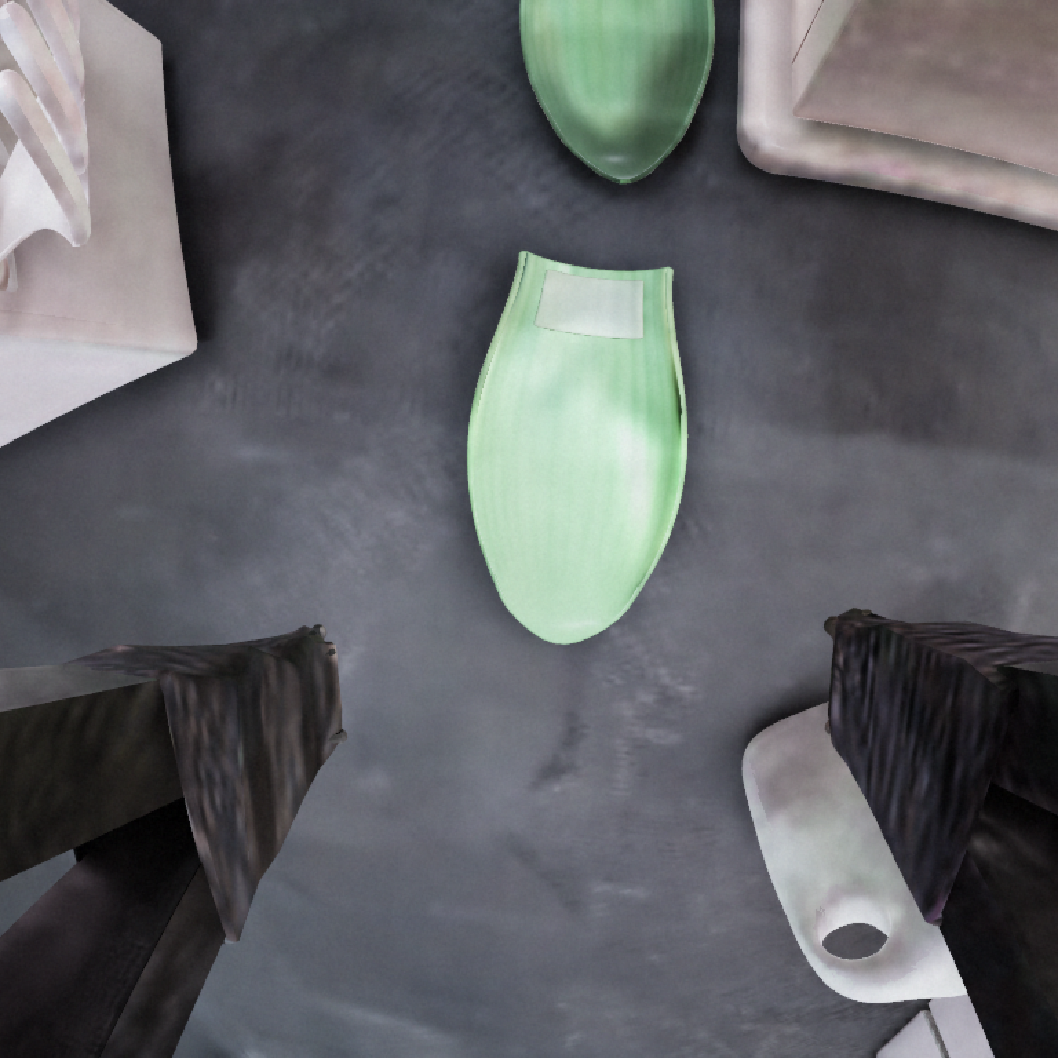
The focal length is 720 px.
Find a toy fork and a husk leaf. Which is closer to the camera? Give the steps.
Toy fork: pixel (37, 186), depth ~ 5.0 cm
Husk leaf: pixel (558, 467), depth ~ 12.3 cm
Depths: 5.0 < 12.3
Closer to the camera: toy fork
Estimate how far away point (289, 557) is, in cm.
13.0
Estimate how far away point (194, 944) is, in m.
0.04
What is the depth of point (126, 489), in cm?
12.8
